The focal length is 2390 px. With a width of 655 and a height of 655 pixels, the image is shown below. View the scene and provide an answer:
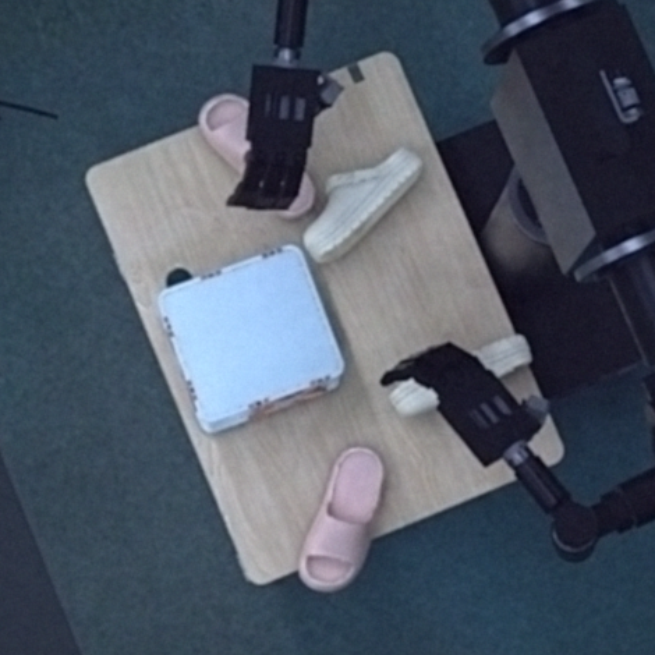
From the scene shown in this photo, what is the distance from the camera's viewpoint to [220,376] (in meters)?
4.05

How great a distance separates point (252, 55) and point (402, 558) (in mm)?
1083

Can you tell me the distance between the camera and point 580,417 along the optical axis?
4.88m

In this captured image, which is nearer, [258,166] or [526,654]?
[258,166]

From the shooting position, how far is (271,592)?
15.766 feet

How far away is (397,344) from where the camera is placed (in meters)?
4.24

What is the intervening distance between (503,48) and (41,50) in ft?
5.49

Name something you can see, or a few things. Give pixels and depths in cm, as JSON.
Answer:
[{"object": "pink slipper", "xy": [363, 470], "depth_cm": 418.3}, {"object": "cream clog", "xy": [328, 241], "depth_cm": 415.6}]

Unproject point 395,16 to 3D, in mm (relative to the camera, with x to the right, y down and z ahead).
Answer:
(141, -648, 4994)

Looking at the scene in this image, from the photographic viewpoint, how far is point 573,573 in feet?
15.86

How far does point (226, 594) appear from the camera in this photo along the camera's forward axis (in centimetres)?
480.2

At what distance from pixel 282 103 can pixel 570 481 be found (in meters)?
1.24

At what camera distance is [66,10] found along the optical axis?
4971 millimetres

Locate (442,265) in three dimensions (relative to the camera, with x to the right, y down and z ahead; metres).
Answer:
(0.205, -0.110, 4.267)

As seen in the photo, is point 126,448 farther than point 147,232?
Yes

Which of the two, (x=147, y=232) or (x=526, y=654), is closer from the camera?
(x=147, y=232)

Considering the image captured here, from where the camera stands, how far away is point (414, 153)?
13.863ft

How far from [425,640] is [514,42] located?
5.443 ft
